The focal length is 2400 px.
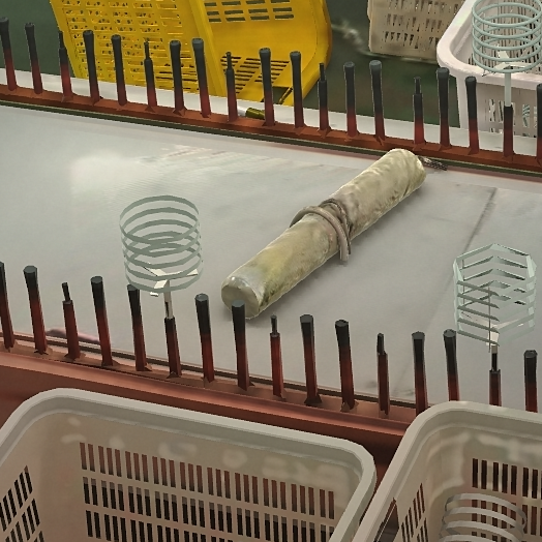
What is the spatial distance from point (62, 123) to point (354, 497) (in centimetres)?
122.7

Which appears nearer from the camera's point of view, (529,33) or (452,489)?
(452,489)

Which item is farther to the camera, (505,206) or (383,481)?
(505,206)

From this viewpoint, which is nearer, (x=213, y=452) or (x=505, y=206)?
(x=213, y=452)

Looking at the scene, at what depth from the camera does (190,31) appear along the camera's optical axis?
536.9cm

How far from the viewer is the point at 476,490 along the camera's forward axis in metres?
3.202

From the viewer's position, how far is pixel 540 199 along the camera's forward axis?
3.768 meters

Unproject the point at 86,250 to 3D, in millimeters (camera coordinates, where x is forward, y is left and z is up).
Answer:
(3727, 287, 31)

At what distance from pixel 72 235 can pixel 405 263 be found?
0.531 metres

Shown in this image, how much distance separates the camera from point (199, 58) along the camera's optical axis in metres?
3.933

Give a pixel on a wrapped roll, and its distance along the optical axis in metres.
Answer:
[318, 233], 3.615 metres

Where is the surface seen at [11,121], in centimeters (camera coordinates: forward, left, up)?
(406.2, 43.8, 25.3)

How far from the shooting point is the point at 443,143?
3.865 m

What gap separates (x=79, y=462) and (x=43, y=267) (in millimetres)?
489

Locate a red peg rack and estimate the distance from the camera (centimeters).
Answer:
[23,94], 410.4 centimeters

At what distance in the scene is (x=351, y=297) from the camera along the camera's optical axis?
11.751 feet

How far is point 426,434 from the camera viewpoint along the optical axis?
3.142 m

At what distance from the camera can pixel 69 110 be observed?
407.4cm

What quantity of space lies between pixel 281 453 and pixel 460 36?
4.610 feet
